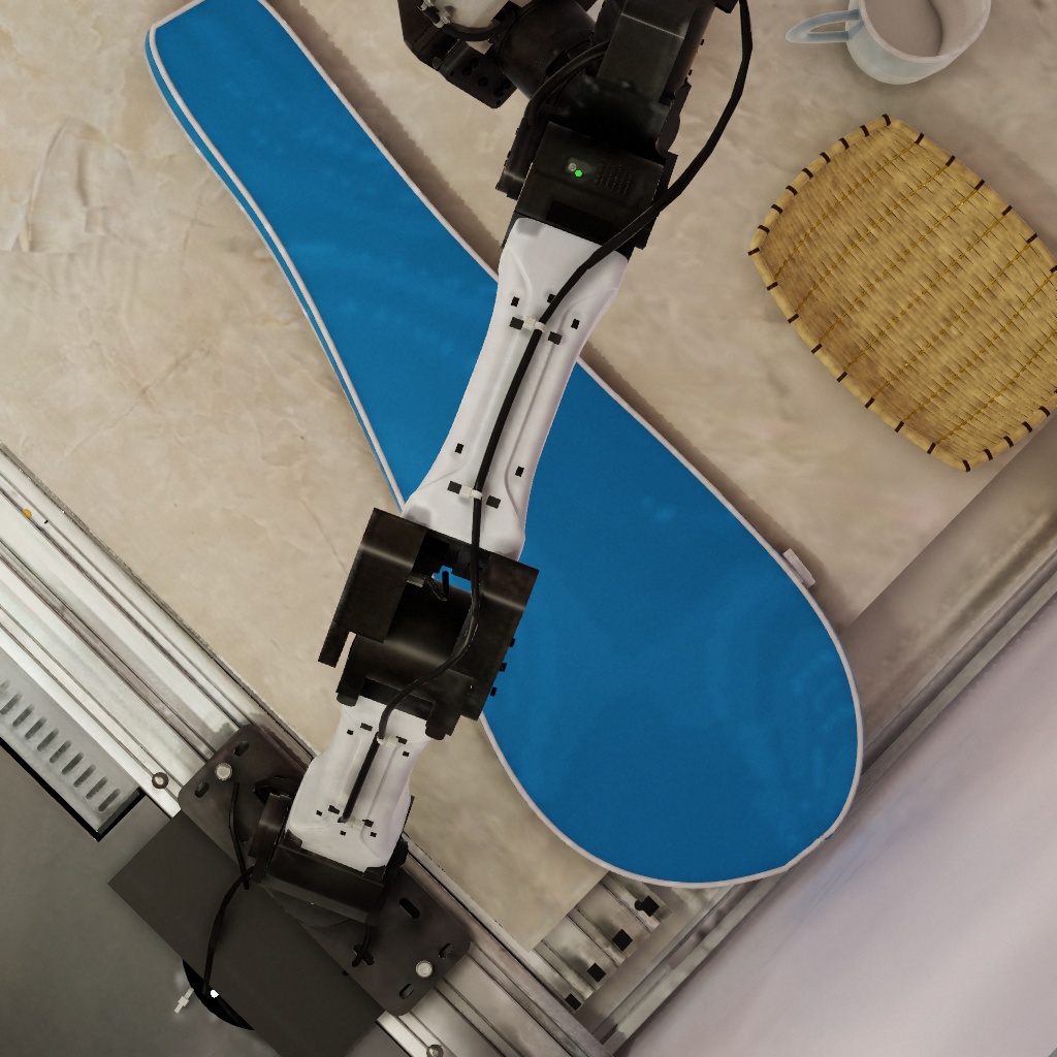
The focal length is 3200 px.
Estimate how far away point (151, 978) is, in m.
2.02
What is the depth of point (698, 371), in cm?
206.9
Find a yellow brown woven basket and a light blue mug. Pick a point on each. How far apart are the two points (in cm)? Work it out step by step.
Yellow brown woven basket: pixel (892, 352), depth ≈ 207.2 cm
Light blue mug: pixel (893, 43), depth ≈ 208.3 cm
Gap in the image plane ≈ 20.1 cm
Depth gap = 208.3 - 207.2 = 1.1 cm
Distance = sqrt(gap in the image plane^2 + depth gap^2) = sqrt(20.1^2 + 1.1^2) = 20.1 cm
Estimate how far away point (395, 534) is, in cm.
161.4
